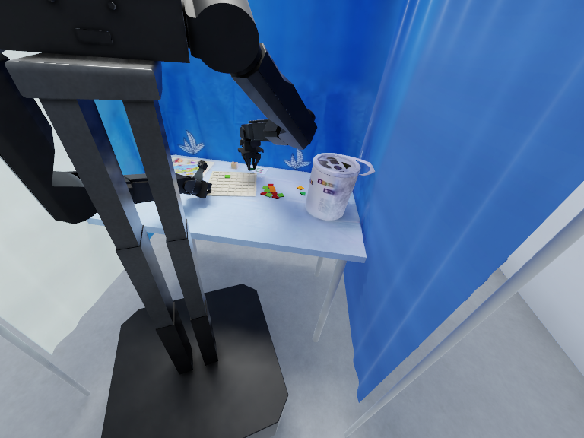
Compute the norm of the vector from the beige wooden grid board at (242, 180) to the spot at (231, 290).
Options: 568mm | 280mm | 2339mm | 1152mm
568mm

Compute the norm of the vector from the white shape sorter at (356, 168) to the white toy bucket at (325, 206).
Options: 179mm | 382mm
179mm

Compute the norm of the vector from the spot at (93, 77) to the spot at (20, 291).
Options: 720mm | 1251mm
720mm

